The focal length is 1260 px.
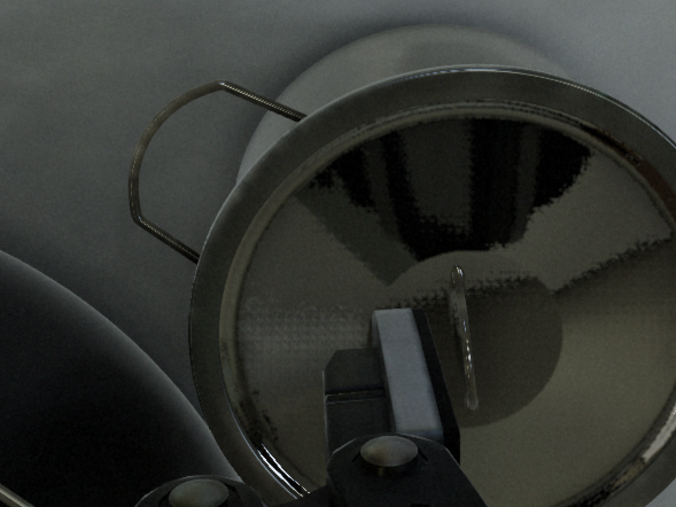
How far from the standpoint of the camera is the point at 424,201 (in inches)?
8.58

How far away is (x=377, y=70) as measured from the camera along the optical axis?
24.0cm

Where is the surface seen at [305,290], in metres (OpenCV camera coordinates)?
(-0.006, 0.007, 0.224)

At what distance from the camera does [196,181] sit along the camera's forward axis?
0.28 m

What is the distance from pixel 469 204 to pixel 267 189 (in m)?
0.04

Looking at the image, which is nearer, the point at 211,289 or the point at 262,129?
the point at 211,289

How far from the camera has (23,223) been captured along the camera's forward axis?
0.939 ft

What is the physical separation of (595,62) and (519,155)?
2.77 inches

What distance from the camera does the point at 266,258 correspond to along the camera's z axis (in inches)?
8.74

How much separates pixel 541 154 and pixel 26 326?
0.10m

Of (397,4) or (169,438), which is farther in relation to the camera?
(397,4)

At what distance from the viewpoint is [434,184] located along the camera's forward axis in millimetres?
217

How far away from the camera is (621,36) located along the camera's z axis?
27.6 centimetres

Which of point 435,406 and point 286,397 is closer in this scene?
point 435,406

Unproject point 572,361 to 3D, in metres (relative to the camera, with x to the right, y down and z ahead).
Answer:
(0.042, 0.020, 0.229)

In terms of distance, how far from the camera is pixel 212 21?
0.27 m

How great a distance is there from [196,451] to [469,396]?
0.06 meters
